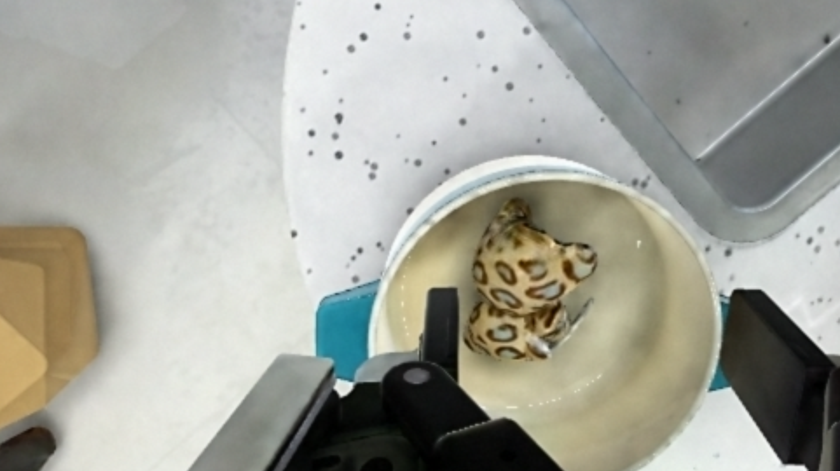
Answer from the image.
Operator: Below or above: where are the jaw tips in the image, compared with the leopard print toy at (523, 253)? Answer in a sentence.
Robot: The jaw tips appear below the leopard print toy at (523, 253) in the image.
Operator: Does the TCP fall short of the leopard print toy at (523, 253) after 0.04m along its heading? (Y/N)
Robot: Y
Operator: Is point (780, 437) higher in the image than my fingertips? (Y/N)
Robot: N.
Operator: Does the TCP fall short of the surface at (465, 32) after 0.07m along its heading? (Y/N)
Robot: Y
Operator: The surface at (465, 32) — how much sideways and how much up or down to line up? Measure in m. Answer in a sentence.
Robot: In the wrist camera view, aligning the jaws with the surface at (465, 32) takes a move of 0.028m left and 0.055m up.
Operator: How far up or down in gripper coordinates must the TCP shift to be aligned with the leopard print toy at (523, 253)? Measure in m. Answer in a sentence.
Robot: The up/down move of the end effector in its own frame that lines it up with the leopard print toy at (523, 253) is 0.018m down.
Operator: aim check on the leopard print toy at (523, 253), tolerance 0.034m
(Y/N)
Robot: Y
